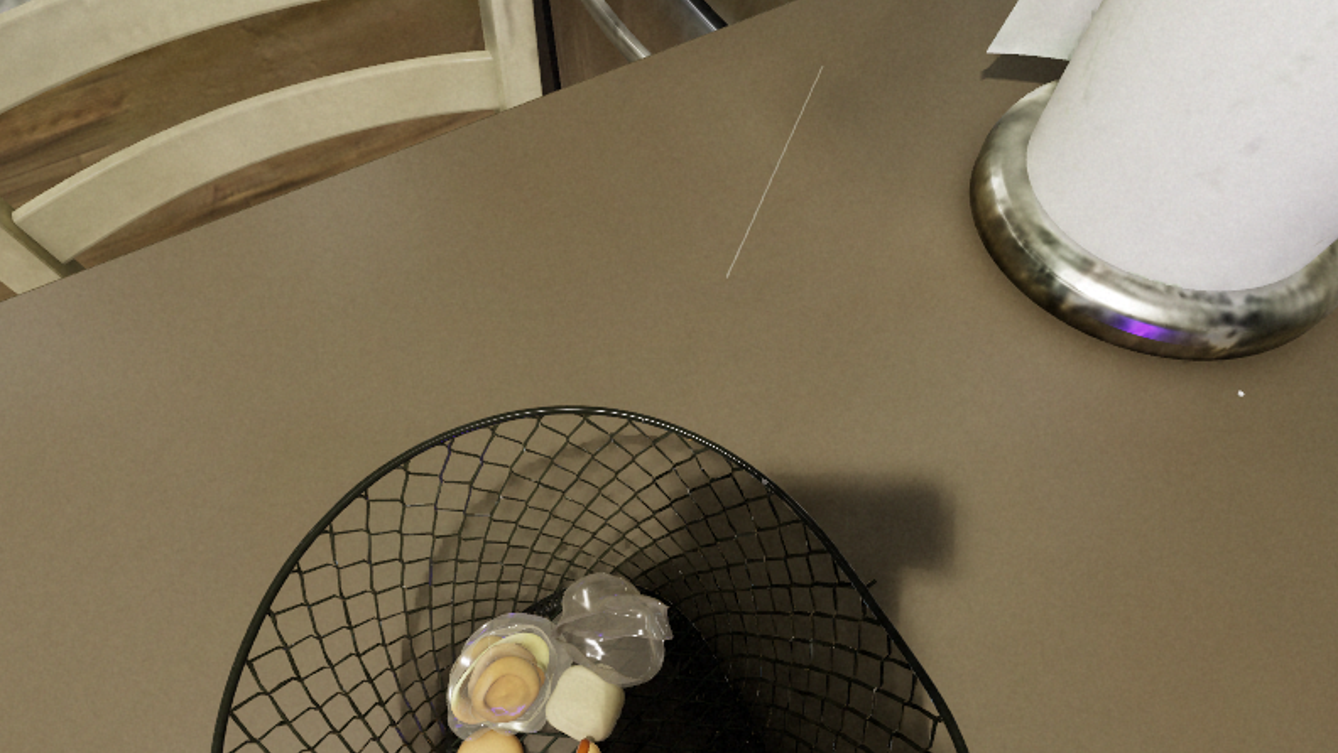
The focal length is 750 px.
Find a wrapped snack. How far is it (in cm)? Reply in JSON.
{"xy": [500, 701], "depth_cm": 26.5}
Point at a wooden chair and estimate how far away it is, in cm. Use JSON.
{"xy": [63, 43], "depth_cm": 48.0}
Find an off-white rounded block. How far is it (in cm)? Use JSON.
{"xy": [592, 716], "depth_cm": 27.5}
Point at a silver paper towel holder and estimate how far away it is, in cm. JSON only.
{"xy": [1016, 233], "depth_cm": 36.1}
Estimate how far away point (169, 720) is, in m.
0.294
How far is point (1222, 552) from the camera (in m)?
0.309
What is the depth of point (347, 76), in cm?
57.4
